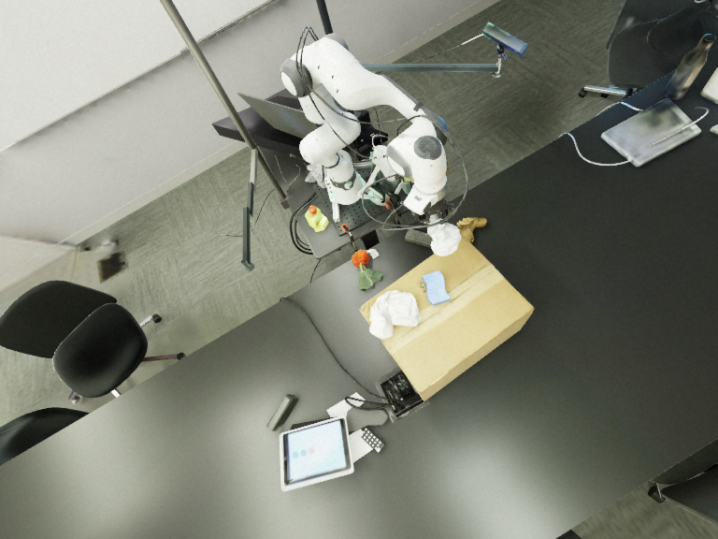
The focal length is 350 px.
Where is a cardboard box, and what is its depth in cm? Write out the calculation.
Position in the image: (486, 293)
Opposite edges: (390, 354), (500, 273)
Size in pixels = √((500 − 390)² + (354 − 273)²) = 137 px
Real size ≈ 46.2 cm
Distance = focal length × real size / size in pixels = 350 × 46.2 / 137 = 118.0 cm
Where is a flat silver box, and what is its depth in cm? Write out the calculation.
Position in the image: (667, 116)
Opposite edges: (618, 151), (686, 114)
Size in pixels = √((686 − 618)² + (151 − 114)²) = 77 px
Real size ≈ 34.2 cm
Distance = focal length × real size / size in pixels = 350 × 34.2 / 77 = 155.5 cm
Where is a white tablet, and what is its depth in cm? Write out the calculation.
Position in the image: (304, 445)
Opposite edges: (280, 462), (350, 443)
Size in pixels = √((350 − 280)² + (462 − 443)²) = 73 px
Real size ≈ 26.9 cm
Distance = focal length × real size / size in pixels = 350 × 26.9 / 73 = 129.0 cm
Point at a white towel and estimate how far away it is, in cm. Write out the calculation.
Position in the image: (405, 302)
Opposite edges: (371, 321), (415, 302)
Size in pixels = √((415 − 371)² + (321 − 302)²) = 48 px
Real size ≈ 16.5 cm
Distance = focal length × real size / size in pixels = 350 × 16.5 / 48 = 120.3 cm
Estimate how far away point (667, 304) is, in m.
1.28
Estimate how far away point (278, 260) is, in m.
2.60
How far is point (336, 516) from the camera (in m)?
1.23
